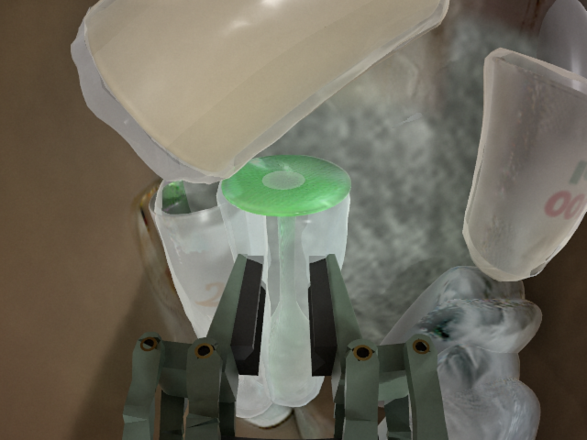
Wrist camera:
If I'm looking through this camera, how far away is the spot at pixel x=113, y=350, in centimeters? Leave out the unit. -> 10
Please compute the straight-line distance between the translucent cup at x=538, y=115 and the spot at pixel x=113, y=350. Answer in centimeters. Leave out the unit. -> 20
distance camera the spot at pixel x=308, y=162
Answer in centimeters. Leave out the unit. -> 15
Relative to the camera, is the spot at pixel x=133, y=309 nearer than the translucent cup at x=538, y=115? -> nope
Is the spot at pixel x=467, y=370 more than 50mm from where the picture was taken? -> yep
